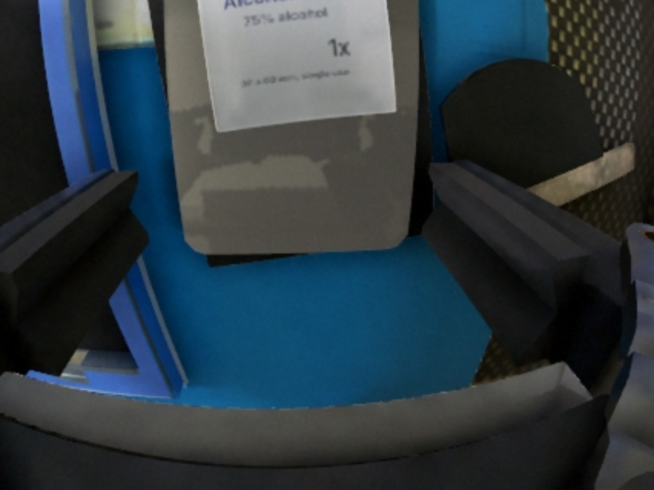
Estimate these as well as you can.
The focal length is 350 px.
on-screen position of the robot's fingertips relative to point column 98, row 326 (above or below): above
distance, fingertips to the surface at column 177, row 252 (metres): 0.047
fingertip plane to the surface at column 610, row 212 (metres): 0.008
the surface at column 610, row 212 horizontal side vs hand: right
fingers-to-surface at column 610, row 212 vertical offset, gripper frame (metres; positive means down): 0.016
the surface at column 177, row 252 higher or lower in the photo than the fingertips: lower
